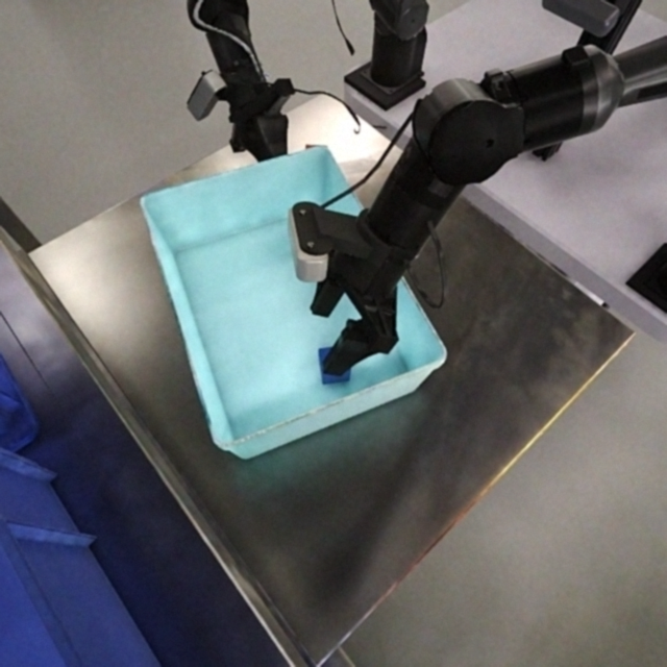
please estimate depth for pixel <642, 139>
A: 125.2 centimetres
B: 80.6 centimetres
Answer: B
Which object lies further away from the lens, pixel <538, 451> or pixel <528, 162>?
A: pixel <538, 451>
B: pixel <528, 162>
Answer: A
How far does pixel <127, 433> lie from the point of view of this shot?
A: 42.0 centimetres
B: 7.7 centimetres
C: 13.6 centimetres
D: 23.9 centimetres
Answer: A
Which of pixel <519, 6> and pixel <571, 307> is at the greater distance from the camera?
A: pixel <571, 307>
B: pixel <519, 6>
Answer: B
